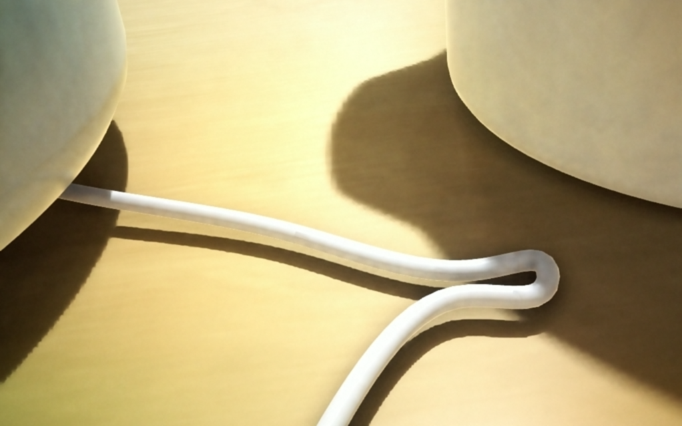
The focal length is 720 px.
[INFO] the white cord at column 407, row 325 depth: 13.6 centimetres
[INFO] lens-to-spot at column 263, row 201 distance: 19.1 centimetres
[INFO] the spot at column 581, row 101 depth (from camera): 16.7 centimetres
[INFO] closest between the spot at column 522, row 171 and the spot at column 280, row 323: The spot at column 280, row 323
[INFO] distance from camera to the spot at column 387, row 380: 13.6 centimetres
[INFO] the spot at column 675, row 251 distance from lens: 15.9 centimetres
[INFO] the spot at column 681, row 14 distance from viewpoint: 14.2 centimetres
